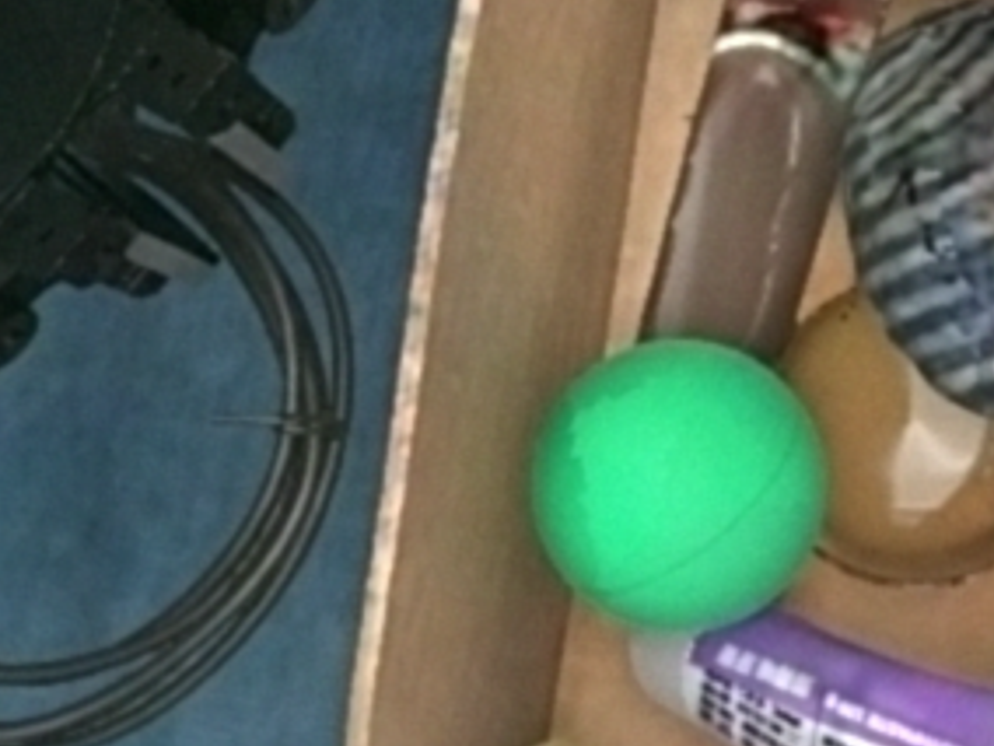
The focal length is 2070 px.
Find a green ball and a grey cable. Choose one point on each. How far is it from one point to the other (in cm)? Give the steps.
Green ball: pixel (694, 453), depth ≈ 43.4 cm
Grey cable: pixel (176, 162), depth ≈ 35.0 cm
Offset across the image ≈ 11.0 cm
Depth offset = 43.4 − 35.0 = 8.4 cm
Distance = √(offset across the image² + depth offset²) = √(11.0² + 8.4²) = 13.8 cm
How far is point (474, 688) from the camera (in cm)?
44.2
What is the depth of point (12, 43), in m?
0.21
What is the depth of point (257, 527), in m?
0.34
